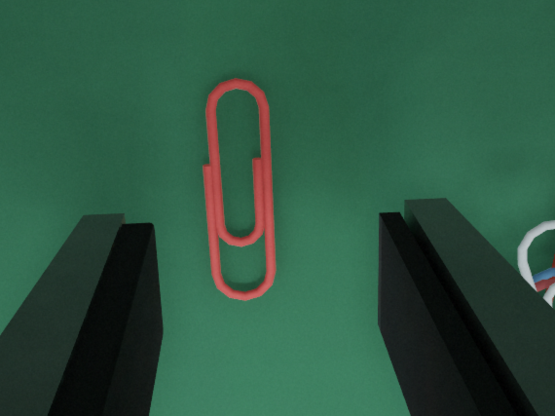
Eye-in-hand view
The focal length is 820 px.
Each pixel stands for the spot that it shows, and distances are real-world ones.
Euclidean distance pixel (144, 278) to pixel (137, 401): 1.2 cm
distance from camera to pixel (122, 231): 7.7 cm
viewer distance to pixel (393, 321): 7.5 cm
real distance pixel (122, 231) to pixel (132, 406): 2.1 cm
